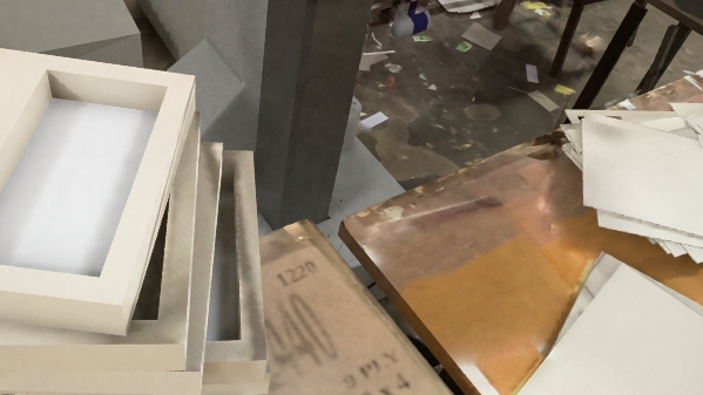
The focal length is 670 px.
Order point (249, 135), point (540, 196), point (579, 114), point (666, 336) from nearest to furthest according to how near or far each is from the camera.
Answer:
point (666, 336), point (540, 196), point (579, 114), point (249, 135)

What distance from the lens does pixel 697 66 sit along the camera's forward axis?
2.48 metres

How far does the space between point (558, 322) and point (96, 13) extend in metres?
1.65

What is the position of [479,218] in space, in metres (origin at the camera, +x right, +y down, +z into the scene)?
(0.112, 0.018, 0.600)

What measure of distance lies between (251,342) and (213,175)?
0.259 ft

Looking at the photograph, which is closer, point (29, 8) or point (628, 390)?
point (628, 390)

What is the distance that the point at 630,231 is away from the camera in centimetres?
56.7

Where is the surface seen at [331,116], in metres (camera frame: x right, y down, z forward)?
(-0.034, -0.137, 1.137)

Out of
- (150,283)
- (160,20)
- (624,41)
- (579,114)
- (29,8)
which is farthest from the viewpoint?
(160,20)

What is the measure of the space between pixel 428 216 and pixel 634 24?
1099 millimetres

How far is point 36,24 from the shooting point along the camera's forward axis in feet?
5.71

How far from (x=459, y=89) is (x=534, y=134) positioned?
0.905 ft

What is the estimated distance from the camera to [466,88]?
2.17 metres

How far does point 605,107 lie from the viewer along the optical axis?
174.8cm

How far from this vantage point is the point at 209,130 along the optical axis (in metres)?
1.25

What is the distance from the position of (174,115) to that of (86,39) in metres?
1.63

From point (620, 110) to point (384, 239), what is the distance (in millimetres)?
340

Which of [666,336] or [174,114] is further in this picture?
[666,336]

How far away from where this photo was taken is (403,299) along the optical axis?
1.737ft

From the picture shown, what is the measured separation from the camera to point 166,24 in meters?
2.01

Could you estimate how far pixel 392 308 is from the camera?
1.56 m

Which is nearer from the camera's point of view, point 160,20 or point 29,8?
point 29,8

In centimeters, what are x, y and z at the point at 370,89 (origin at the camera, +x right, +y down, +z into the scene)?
(5.8, -33.6, 208.8)
